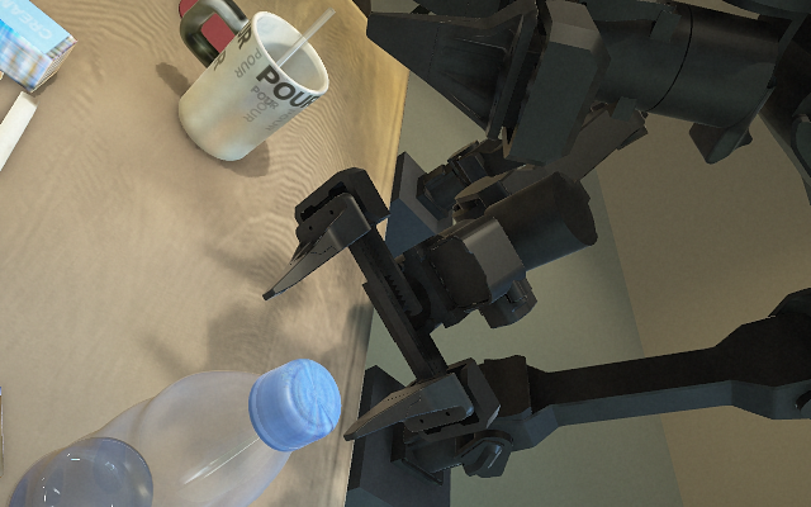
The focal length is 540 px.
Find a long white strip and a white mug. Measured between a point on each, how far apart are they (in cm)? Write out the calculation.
Long white strip: at (12, 134), depth ≈ 38.9 cm
White mug: at (237, 91), depth ≈ 49.8 cm
Offset in the image plane ≈ 14.3 cm
Depth offset = 49.8 − 38.9 = 10.9 cm
Distance = √(offset in the image plane² + depth offset²) = √(14.3² + 10.9²) = 18.0 cm
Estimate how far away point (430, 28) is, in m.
0.243
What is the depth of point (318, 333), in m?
0.557
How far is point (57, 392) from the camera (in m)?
0.342
